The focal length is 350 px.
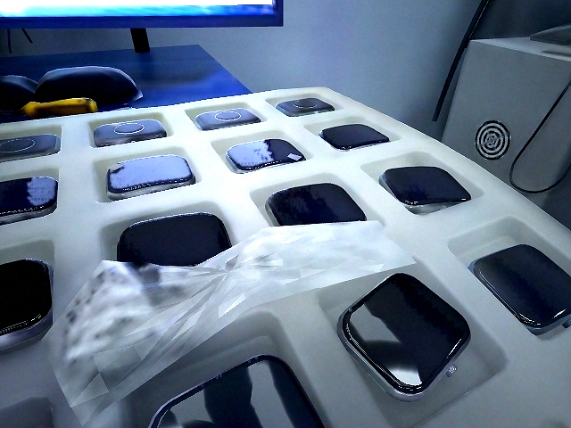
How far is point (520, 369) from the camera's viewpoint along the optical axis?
0.416 ft

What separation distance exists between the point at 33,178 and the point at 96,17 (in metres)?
0.446

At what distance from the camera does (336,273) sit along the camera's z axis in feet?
0.478

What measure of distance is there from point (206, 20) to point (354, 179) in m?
0.486

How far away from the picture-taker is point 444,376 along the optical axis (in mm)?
134

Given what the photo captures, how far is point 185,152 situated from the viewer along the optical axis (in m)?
0.232

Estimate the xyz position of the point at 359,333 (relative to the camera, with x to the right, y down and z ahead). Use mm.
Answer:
(28, 45, 132)

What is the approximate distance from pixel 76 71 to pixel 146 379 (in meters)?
0.482

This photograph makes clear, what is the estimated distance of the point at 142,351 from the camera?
11.2 cm

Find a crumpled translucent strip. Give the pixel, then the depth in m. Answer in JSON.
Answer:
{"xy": [124, 340], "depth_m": 0.115}

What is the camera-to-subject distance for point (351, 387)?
0.377ft

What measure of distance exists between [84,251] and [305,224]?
0.326 ft

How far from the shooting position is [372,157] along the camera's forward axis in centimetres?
22.9

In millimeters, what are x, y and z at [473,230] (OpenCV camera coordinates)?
(98, 9, 181)

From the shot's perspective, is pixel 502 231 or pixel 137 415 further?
pixel 502 231

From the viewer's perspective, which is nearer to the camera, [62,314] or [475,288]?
[62,314]

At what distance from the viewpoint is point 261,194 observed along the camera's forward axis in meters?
0.197

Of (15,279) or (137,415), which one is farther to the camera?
(15,279)
